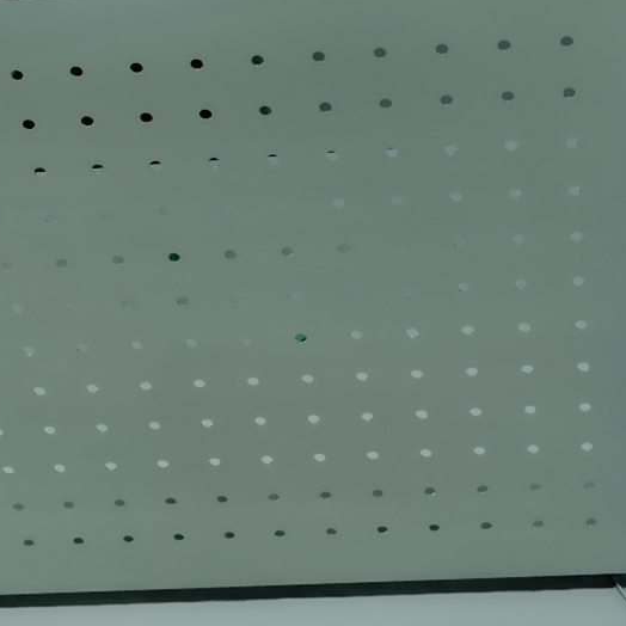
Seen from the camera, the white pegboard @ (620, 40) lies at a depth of 926 millimeters.
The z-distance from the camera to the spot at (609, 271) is 1007 millimeters.
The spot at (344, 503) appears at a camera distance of 1114 millimeters.
